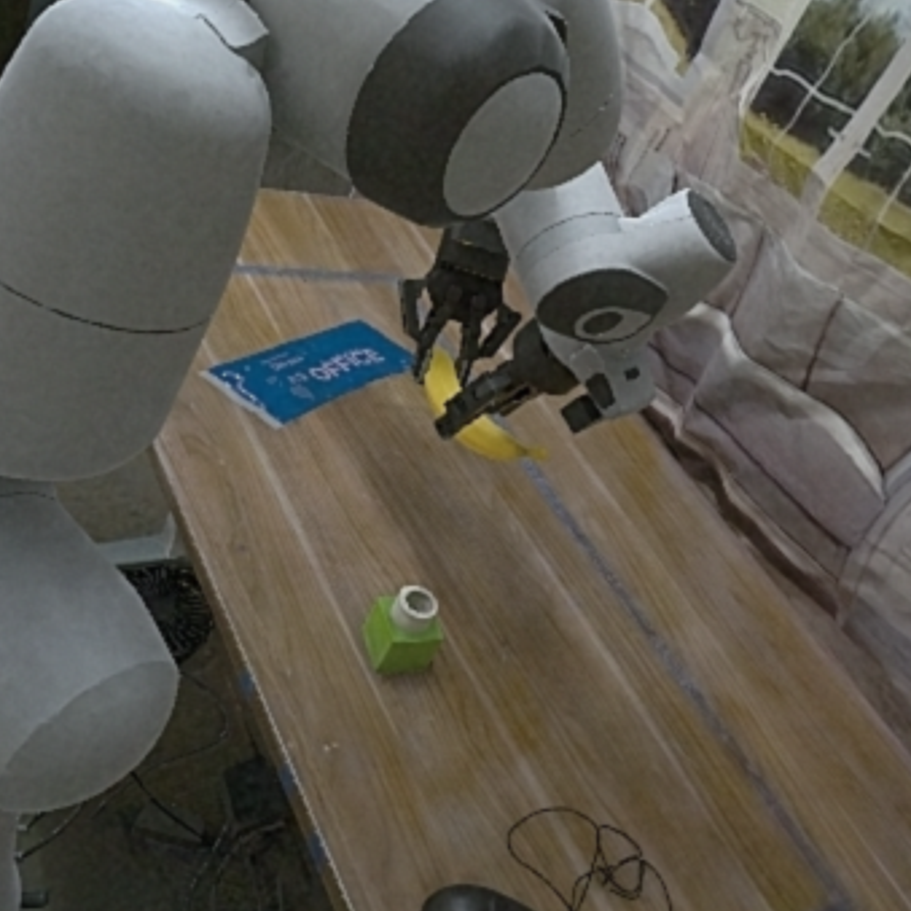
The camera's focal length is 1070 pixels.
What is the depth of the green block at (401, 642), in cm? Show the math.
Real size ≈ 7.7 cm
Opposite edges: (363, 623), (432, 658)
Apparent size = √((432 - 363)² + (658 - 623)²) = 77 px
Distance = focal length · real size / apparent size = 1070 · 7.7 / 77 = 107.0 cm
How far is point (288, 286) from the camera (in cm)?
147.5
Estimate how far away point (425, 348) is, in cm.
109.3
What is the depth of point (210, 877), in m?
1.697
